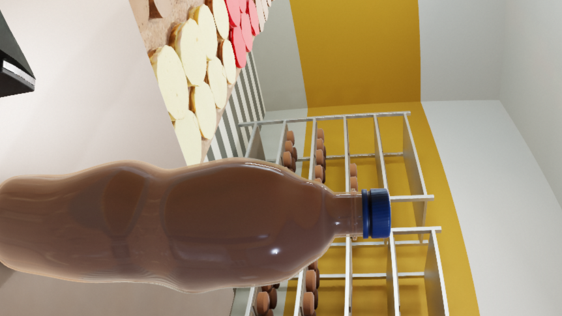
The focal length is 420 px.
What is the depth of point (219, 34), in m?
1.098
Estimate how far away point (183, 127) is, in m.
0.870
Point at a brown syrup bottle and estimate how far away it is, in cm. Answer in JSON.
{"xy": [227, 221], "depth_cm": 21.2}
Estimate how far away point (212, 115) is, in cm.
103.8
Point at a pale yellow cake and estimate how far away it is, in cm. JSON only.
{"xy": [193, 56], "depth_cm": 88.8}
